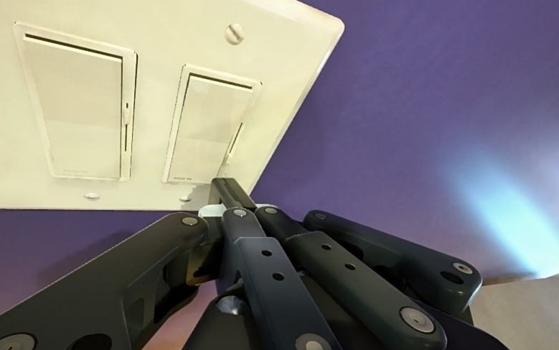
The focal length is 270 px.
The spot at 110,34 or the spot at 308,92: which one is nearer the camera?
The spot at 110,34.

Give the range difference of the light switch @ 204,111 relative to the spot at 232,8.
Roughly 2.2 centimeters.

Would you say the spot at 222,70 lies more than 23 centimeters from where the camera is?
No.

Give me the depth of the spot at 78,187.
Roughly 12.9 centimeters.

What's the camera's distance to the spot at 379,103?
Roughly 14.9 centimeters.

The spot at 343,221 — depth?
Roughly 10.4 centimeters.

